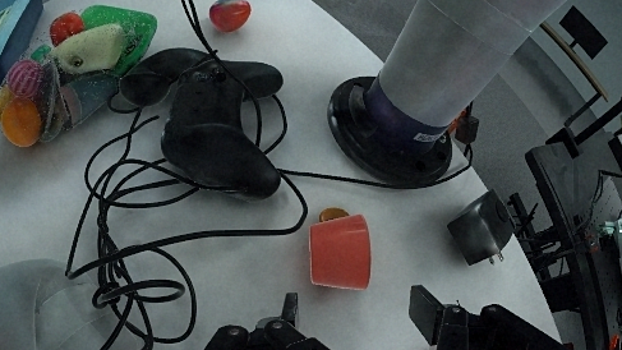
- the small red toy at (225, 13) lateral offset from jaws: left 13.5 cm
- the red toy cup at (333, 266) lateral displacement relative to the gripper: left 1.0 cm
- lateral and vertical fingertip move to the black game controller at (187, 134): left 12.2 cm, up 11.0 cm
- the black plug adapter at (477, 242) distance to camera: 22.8 cm
- the black plug adapter at (477, 242) lateral offset relative to the gripper: right 13.5 cm
- the red toy cup at (333, 266) forward distance from tips along the approach axis: 2.2 cm
